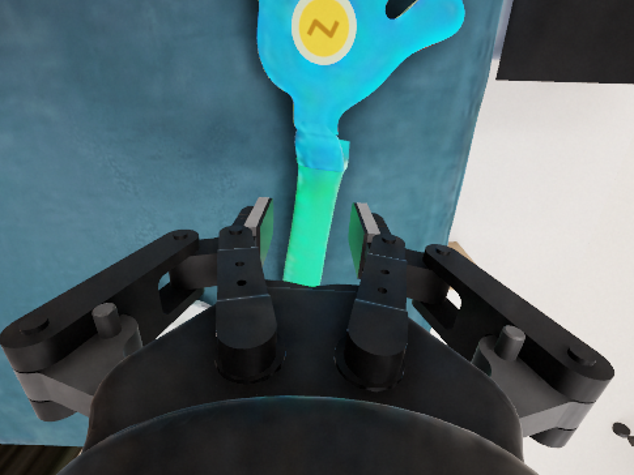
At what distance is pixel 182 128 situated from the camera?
20.2cm

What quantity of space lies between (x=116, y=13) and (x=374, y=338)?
0.224m

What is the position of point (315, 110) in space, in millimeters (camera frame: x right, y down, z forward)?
(-1, -74, 178)

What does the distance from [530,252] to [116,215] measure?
1164mm

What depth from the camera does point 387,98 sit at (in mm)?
194

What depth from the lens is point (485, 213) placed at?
0.963 m

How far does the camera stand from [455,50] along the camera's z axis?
0.182 metres

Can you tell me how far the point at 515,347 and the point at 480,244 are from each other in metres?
1.053

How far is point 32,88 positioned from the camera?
19.0 centimetres

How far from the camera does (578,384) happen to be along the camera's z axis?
6.9 cm

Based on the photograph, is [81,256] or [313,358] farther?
[81,256]

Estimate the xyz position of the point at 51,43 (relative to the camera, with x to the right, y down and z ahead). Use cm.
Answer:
(-15.9, -11.7, 17.8)

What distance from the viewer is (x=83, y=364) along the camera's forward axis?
0.227ft

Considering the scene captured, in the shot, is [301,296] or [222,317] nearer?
[222,317]

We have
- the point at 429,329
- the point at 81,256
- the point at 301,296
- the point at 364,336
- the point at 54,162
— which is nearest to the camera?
the point at 364,336

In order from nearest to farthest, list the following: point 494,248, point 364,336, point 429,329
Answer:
point 364,336 < point 429,329 < point 494,248

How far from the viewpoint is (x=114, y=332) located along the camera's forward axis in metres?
0.076

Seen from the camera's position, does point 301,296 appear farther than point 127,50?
No

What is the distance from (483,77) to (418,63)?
0.135 feet

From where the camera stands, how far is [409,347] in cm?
7.2

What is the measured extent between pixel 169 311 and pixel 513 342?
100mm

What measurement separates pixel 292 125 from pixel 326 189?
0.162 ft

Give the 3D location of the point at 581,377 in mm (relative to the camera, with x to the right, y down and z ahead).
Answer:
(56, 30, 68)
